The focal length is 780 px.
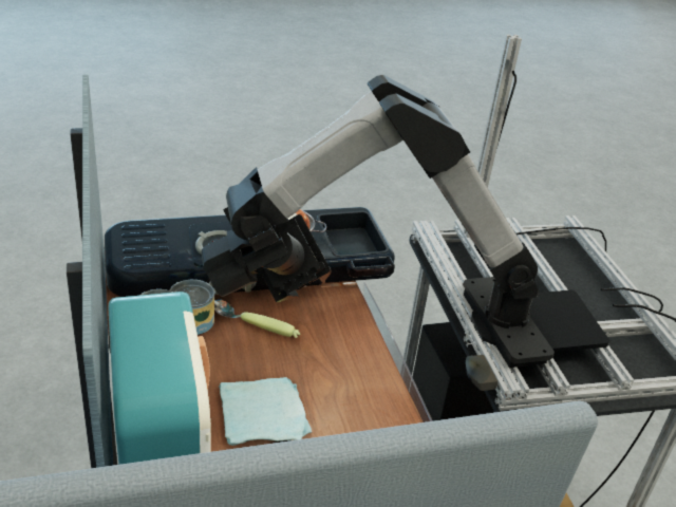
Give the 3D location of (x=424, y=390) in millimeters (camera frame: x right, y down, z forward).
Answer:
(177, 281, 1600)

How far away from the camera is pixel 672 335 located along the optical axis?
1.271 m

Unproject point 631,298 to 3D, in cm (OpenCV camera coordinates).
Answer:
(51.3, 7.9, 136.3)

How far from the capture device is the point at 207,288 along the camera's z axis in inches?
46.36

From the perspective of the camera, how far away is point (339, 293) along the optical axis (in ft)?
4.210

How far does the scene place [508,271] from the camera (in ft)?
3.710

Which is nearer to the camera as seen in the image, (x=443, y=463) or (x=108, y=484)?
(x=108, y=484)

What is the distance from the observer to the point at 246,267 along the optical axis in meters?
1.042

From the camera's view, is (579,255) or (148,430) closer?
(148,430)

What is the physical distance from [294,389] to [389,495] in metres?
0.325

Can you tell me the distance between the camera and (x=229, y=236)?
1.045m

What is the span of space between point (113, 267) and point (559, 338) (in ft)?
2.308

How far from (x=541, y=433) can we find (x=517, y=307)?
0.422 m

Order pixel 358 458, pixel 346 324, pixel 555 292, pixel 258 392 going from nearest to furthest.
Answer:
1. pixel 358 458
2. pixel 258 392
3. pixel 346 324
4. pixel 555 292

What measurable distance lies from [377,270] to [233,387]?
33.6cm

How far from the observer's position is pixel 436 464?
763 millimetres

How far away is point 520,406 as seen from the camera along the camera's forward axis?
1.145 metres

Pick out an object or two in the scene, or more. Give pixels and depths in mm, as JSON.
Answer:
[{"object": "spoon", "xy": [252, 319], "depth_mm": 1187}, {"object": "light blue cloth", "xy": [269, 413], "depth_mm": 1034}]
